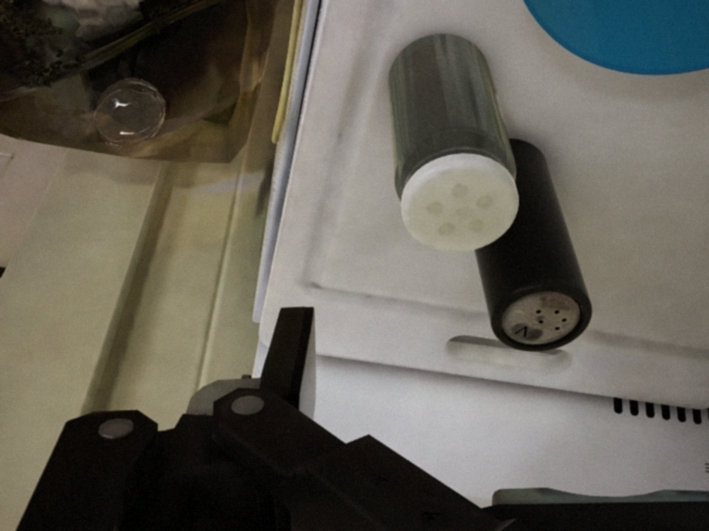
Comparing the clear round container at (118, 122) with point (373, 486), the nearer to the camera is point (373, 486).
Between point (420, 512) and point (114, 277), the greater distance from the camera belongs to point (114, 277).
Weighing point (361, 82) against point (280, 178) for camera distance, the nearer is point (361, 82).
